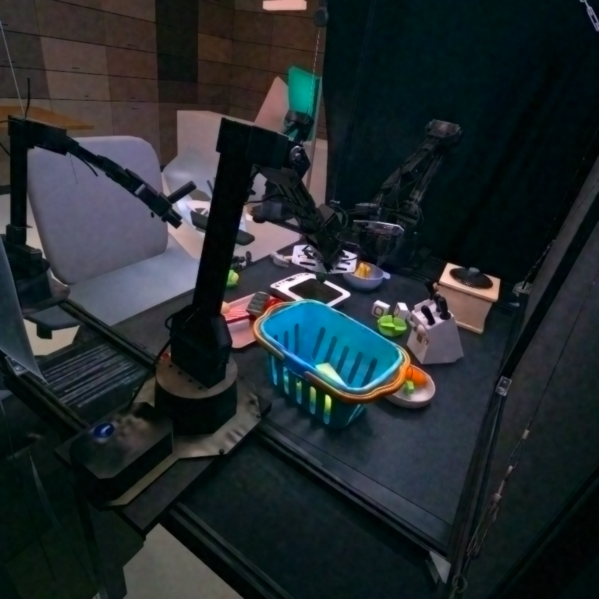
The black pot lid near <477, 281>: less than 2000mm from camera? yes
Which is nearest the camera out of the surface at <480, 37> and the blue basket near <345, 410>? Of the two, the surface at <480, 37> and the blue basket near <345, 410>, the one nearest the camera is the blue basket near <345, 410>.
does the surface at <132, 391> sit closer to the lens than the surface at <551, 357> does no
How distant is the surface at <289, 270> from the black pot lid near <477, 281>? A string stretched from the black pot lid near <477, 281> to the surface at <289, 270> would measure 535mm.
If I'm looking through this camera, how far away is the surface at <519, 280>? The camera sees the surface at <519, 280> at a depth of 1307mm.
What's the distance to the surface at <107, 455> from the camera position? The distance between the camera and the surface at <107, 455> comes out to 489mm.
How far does the camera sit from the surface at <289, 270>? The scene depth at the surface at <289, 270> is 1203mm.
If you measured straight from the surface at <480, 37> to the blue basket near <345, 410> with a ruler, what would you get? The Euclidean distance from the surface at <480, 37> to the blue basket near <345, 410> measures 1165mm.
